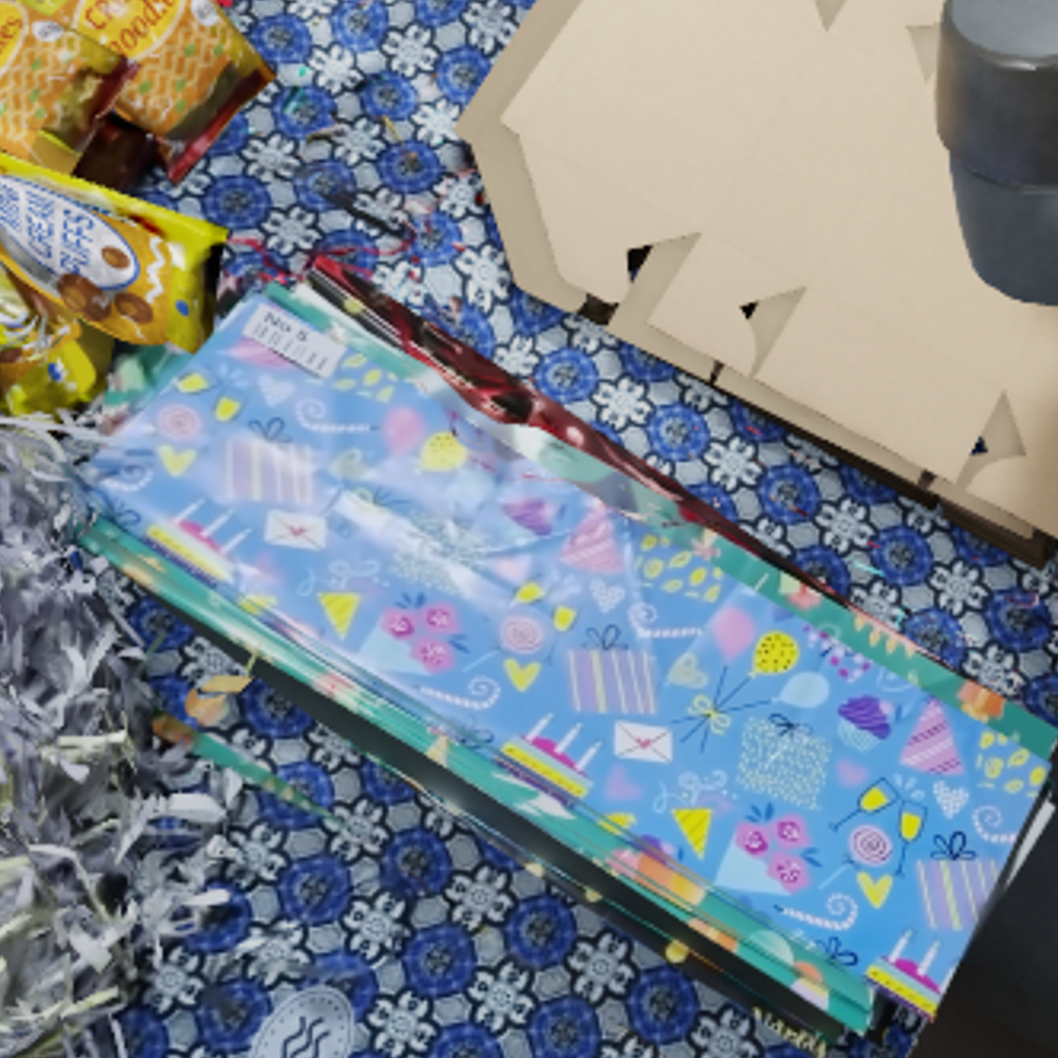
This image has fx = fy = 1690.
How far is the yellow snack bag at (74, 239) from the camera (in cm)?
93.6
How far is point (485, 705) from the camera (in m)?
0.878
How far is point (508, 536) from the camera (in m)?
0.930
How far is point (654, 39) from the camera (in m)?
1.059
